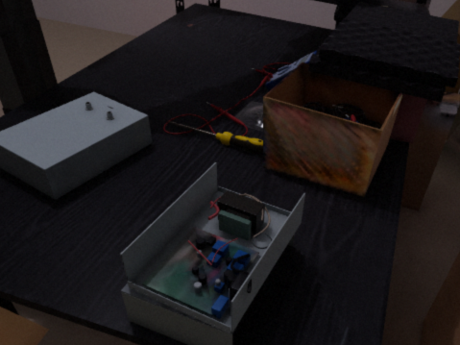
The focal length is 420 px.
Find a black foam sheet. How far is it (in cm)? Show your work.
Pixel: (429, 50)
Edge pixels: (328, 36), (458, 65)
Size in pixels = √((458 - 328)² + (65 - 36)²) = 133 px
Real size ≈ 25.2 cm
Depth = focal length × real size / size in pixels = 420 × 25.2 / 133 = 79.6 cm
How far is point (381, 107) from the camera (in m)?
0.83
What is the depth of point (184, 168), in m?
0.76
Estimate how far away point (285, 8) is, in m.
2.78
